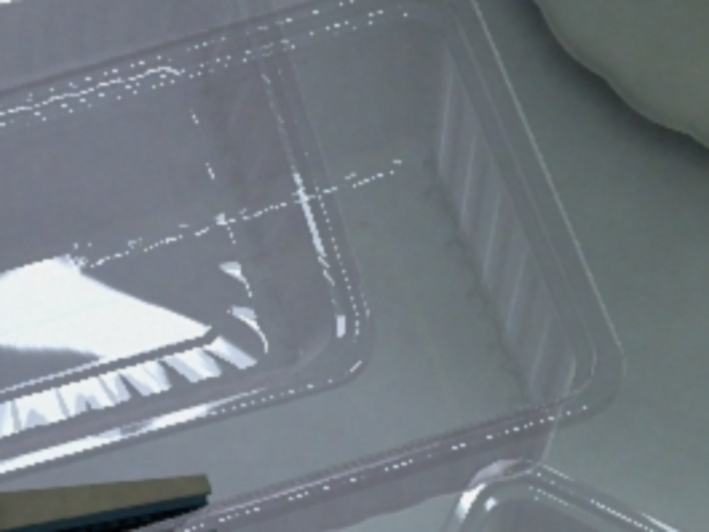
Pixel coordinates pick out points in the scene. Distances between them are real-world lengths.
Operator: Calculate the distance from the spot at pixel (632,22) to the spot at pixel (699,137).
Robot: Approximately 6.6 cm.
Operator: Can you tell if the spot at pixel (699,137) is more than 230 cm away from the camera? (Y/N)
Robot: N.
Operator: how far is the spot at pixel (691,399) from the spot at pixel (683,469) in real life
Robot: Approximately 1.8 cm.
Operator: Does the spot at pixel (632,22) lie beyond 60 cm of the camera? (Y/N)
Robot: Y.
